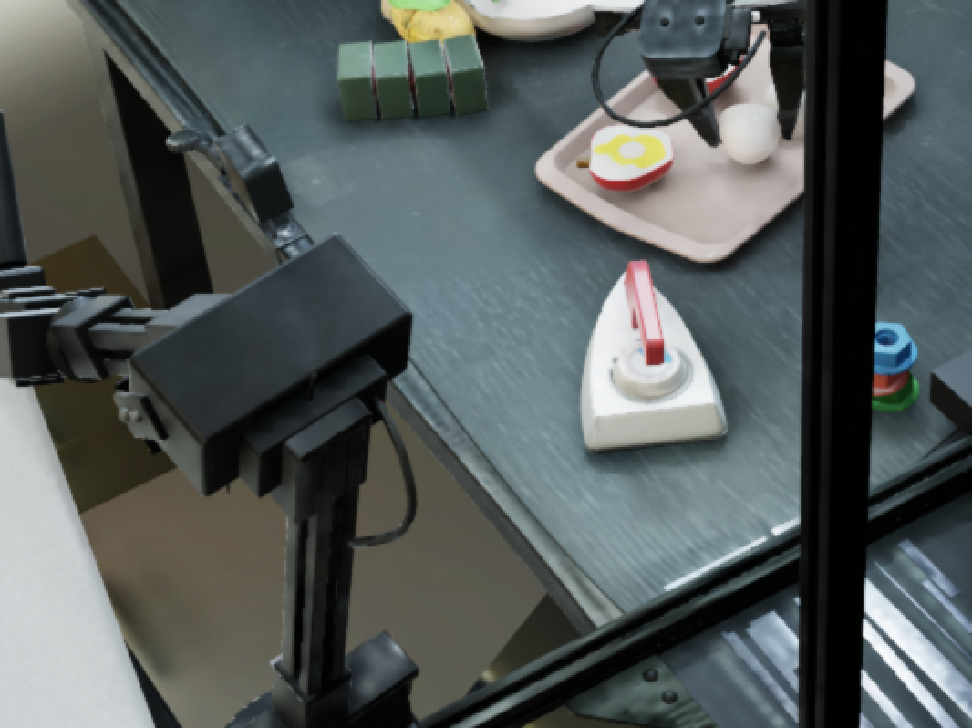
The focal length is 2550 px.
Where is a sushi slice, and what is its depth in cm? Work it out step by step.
Location: (391, 92)
Opposite edges: (389, 42), (397, 118)
Size in pixels = √((397 - 389)² + (118 - 42)²) = 76 px
Actual size ≈ 4.9 cm
Depth = focal length × actual size / size in pixels = 2550 × 4.9 / 76 = 164.4 cm
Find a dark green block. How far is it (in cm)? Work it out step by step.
Location: (352, 90)
Opposite edges: (352, 44), (361, 120)
Size in pixels = √((361 - 352)² + (120 - 44)²) = 77 px
Actual size ≈ 4.9 cm
Depth = focal length × actual size / size in pixels = 2550 × 4.9 / 77 = 162.3 cm
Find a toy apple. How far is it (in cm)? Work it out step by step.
Location: (617, 146)
Opposite edges: (578, 158), (674, 158)
Size in pixels = 674 - 578 = 96 px
Actual size ≈ 5.9 cm
Depth = focal length × actual size / size in pixels = 2550 × 5.9 / 96 = 156.7 cm
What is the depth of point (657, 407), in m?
1.405
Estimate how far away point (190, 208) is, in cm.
230.1
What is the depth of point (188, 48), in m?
1.725
